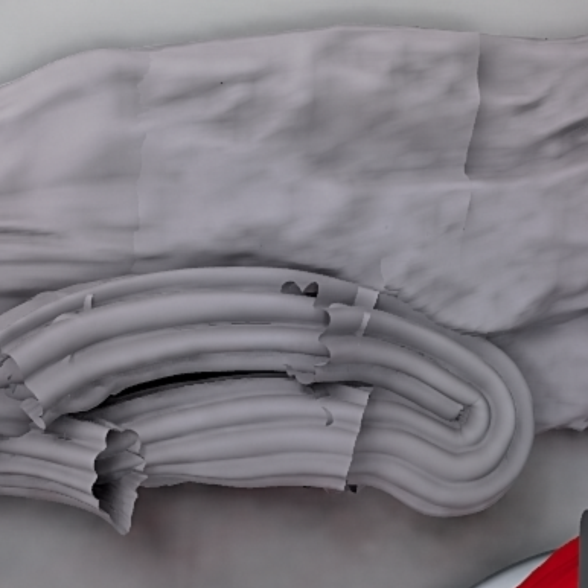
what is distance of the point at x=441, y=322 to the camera About 29.6 centimetres.
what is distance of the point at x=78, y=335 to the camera About 25.3 centimetres.
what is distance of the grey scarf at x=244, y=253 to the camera About 27.9 centimetres.
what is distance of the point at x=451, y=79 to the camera About 27.9 centimetres.
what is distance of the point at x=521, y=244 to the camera About 29.7 centimetres.
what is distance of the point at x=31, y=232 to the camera About 25.7 centimetres.
